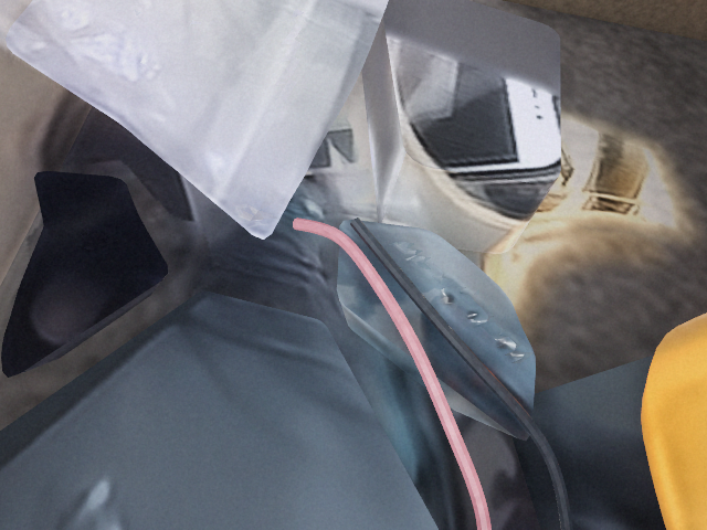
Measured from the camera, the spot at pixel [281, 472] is 111 millimetres away.
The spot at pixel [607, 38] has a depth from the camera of 316 millimetres.
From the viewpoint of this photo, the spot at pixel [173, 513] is 103 millimetres away.
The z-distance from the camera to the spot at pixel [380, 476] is 115 millimetres.
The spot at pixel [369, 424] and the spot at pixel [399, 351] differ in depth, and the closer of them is the spot at pixel [369, 424].
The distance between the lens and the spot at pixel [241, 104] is 141 millimetres.
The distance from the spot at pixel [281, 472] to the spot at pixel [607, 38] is 296 millimetres.
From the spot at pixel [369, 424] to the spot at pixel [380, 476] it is 10 millimetres.
